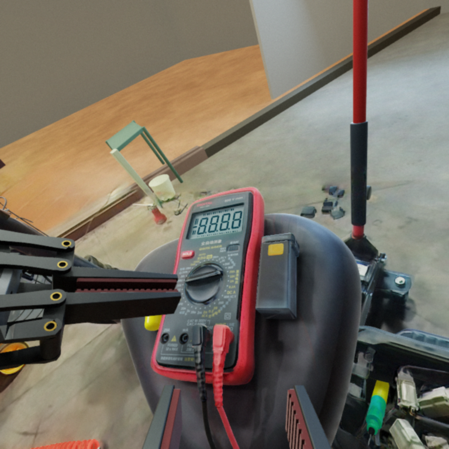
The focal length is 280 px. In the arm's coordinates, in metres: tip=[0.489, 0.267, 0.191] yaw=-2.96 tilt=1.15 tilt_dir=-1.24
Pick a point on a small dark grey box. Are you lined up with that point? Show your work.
Small dark grey box: at (282, 252)
Going straight down, the gripper lands: below the image
Error right in the image ≈ 0.037 m
Error up in the image ≈ 0.121 m
Image right, in the arm's axes = (cos(yaw), sin(yaw)) = (cos(-2.96), sin(-2.96)) = (-0.984, -0.181)
Image up, in the arm's axes = (-sin(yaw), cos(yaw)) = (0.181, -0.984)
Move = error right × image right + error up × image up = 0.037 × (-0.984, -0.181) + 0.121 × (0.181, -0.984) = (-0.015, -0.126) m
New position = tip + move = (0.489, 0.267) + (-0.015, -0.126) = (0.474, 0.141) m
Length of the move = √((-0.015)² + (-0.126)²) = 0.127 m
Lined up (within 0.02 m)? 0.127 ≥ 0.02, so no
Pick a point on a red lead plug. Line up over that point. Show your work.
Red lead plug: at (227, 338)
Going straight down, the gripper lands: below the image
Error right in the image ≈ -0.015 m
Error up in the image ≈ 0.058 m
Image right, in the arm's axes = (cos(yaw), sin(yaw)) = (cos(-2.96), sin(-2.96)) = (-0.984, -0.181)
Image up, in the arm's axes = (-sin(yaw), cos(yaw)) = (0.181, -0.984)
Move = error right × image right + error up × image up = -0.015 × (-0.984, -0.181) + 0.058 × (0.181, -0.984) = (0.025, -0.054) m
New position = tip + move = (0.489, 0.267) + (0.025, -0.054) = (0.514, 0.213) m
Length of the move = √(0.025² + (-0.054)²) = 0.060 m
Lined up before the move (within 0.02 m)? 0.060 ≥ 0.02, so no
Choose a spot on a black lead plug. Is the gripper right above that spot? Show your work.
Black lead plug: at (199, 339)
Going straight down, the gripper lands: below the image
Error right in the image ≈ -0.037 m
Error up in the image ≈ 0.060 m
Image right, in the arm's axes = (cos(yaw), sin(yaw)) = (cos(-2.96), sin(-2.96)) = (-0.984, -0.181)
Image up, in the arm's axes = (-sin(yaw), cos(yaw)) = (0.181, -0.984)
Move = error right × image right + error up × image up = -0.037 × (-0.984, -0.181) + 0.060 × (0.181, -0.984) = (0.047, -0.052) m
New position = tip + move = (0.489, 0.267) + (0.047, -0.052) = (0.536, 0.215) m
Length of the move = √(0.047² + (-0.052)²) = 0.070 m
Lined up (within 0.02 m)? 0.070 ≥ 0.02, so no
